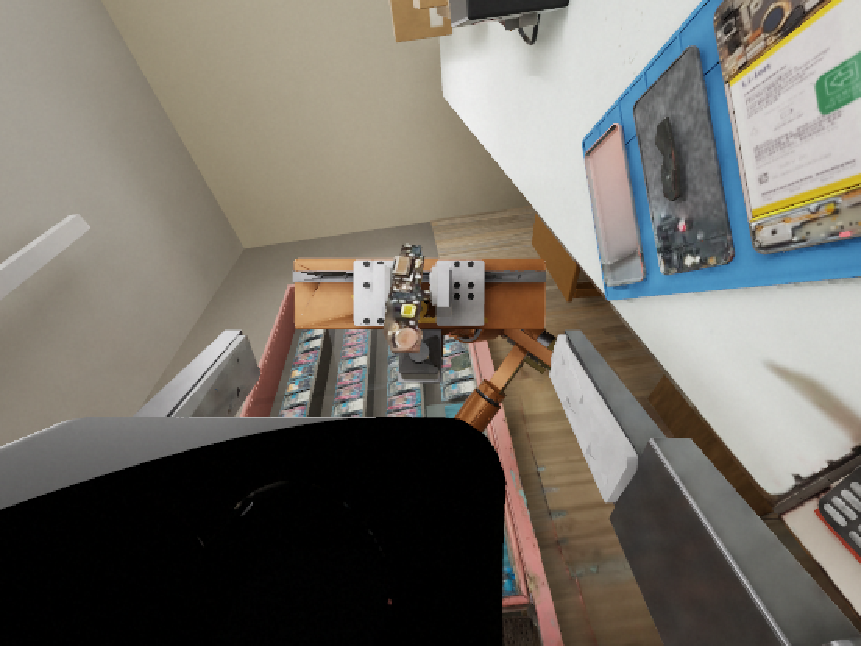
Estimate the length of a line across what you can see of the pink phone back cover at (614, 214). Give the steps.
Real size ~ 16.2 cm
Opposite edges: (601, 135), (626, 283)
Size in the image = sqrt((626 - 601)**2 + (283 - 135)**2) = 150 px
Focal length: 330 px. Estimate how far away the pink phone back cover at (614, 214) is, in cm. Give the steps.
Distance = focal length * real size / size in the image = 330 * 16.2 / 150 = 35.6 cm
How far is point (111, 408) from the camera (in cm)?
141.7
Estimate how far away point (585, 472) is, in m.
1.124
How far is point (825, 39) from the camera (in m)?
0.162
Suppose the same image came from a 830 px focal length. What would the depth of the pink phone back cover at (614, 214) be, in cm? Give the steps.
Distance = focal length * real size / size in the image = 830 * 16.2 / 150 = 89.6 cm
